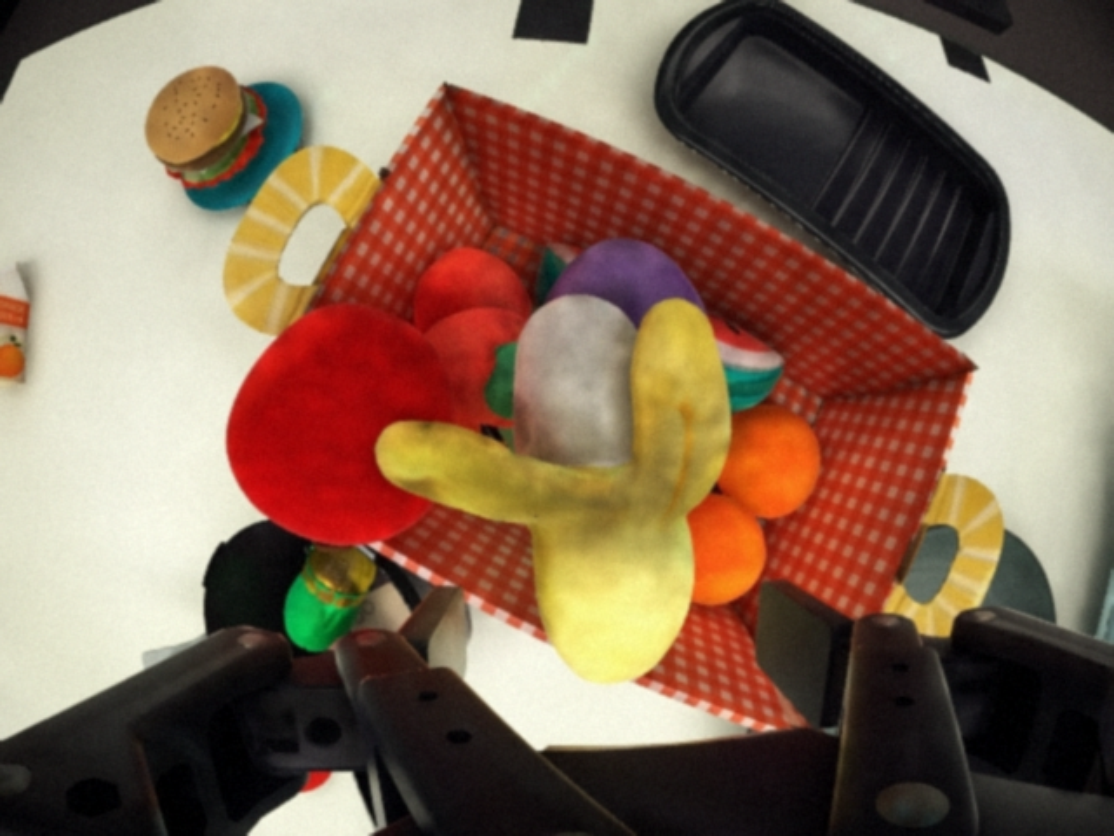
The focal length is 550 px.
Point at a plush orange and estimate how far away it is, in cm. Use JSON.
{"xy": [759, 438], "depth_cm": 24.4}
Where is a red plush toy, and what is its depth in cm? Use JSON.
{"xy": [296, 391], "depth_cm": 14.2}
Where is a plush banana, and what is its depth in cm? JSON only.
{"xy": [611, 551], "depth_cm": 13.4}
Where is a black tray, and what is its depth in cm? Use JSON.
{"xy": [893, 230], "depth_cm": 28.9}
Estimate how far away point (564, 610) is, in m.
0.142
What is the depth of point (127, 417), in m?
0.293
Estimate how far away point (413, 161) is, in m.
0.205
